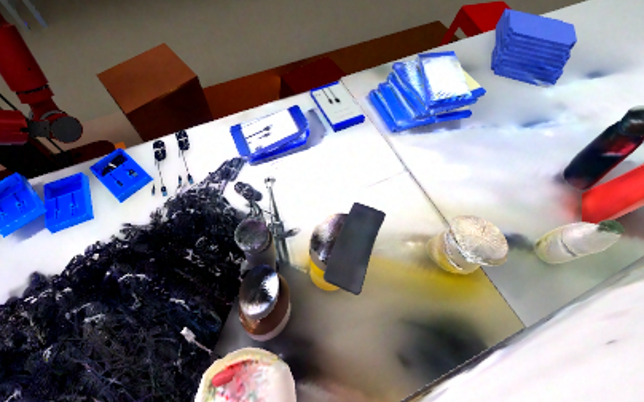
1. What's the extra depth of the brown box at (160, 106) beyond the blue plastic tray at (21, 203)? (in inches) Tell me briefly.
The brown box at (160, 106) is farther by 21.5 inches.
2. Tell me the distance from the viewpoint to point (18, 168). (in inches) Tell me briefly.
48.0 inches, roughly.
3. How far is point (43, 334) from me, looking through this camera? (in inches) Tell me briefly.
Somewhere near 22.1 inches.
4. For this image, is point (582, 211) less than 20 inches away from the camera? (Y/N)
N
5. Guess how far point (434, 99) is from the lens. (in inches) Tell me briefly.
Its depth is about 33.8 inches.
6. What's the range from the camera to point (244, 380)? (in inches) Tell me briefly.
Somewhere near 19.1 inches.
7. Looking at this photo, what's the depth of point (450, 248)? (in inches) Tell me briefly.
The depth is 26.4 inches.
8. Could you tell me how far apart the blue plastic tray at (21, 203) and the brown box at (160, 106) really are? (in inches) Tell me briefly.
26.8 inches
